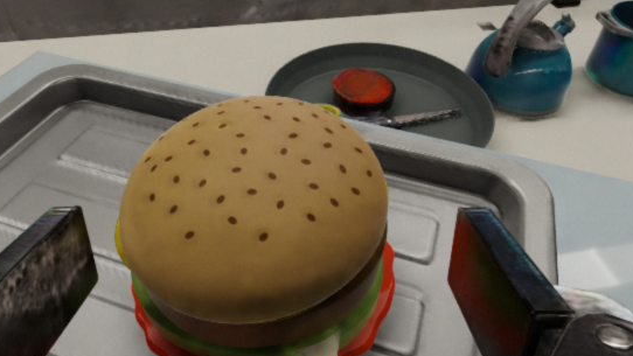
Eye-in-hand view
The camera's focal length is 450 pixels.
From the lens, the teal kettle at (x=533, y=91) is about 51.4cm away.
The hamburger toy at (x=301, y=196) sits 9.4cm from the camera.
With pixel (x=116, y=320) set to zero depth, pixel (x=266, y=19) sits at 84.6cm.
